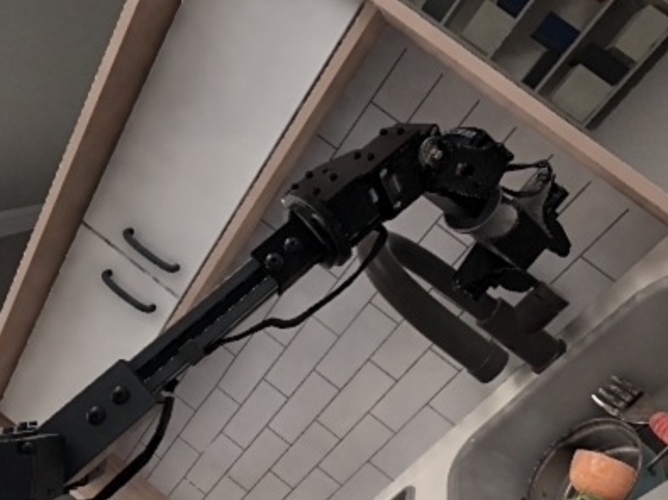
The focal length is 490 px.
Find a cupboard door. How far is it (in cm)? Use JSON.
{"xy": [233, 36], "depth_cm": 38.3}
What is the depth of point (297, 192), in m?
0.257
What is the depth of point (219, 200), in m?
0.429
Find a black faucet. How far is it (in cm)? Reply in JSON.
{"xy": [560, 302], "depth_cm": 39.1}
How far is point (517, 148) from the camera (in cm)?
40.3
